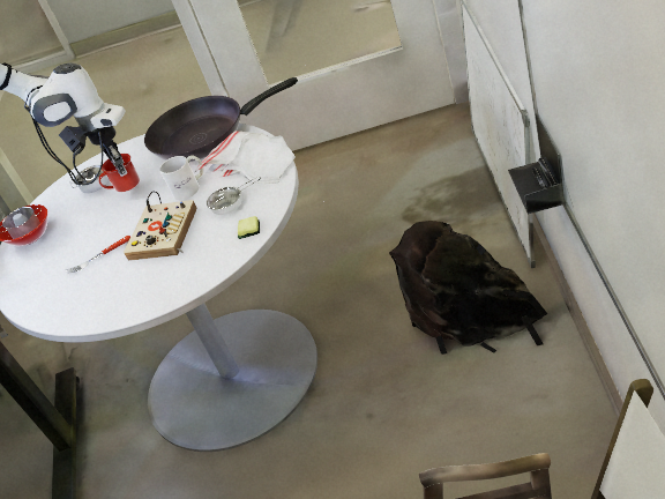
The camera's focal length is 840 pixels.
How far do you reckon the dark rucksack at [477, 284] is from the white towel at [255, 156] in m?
approximately 0.76 metres
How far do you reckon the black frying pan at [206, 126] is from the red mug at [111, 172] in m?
approximately 0.38 metres
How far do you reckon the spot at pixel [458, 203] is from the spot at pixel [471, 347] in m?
approximately 0.73 metres
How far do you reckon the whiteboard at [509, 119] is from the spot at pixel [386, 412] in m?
approximately 1.02 metres
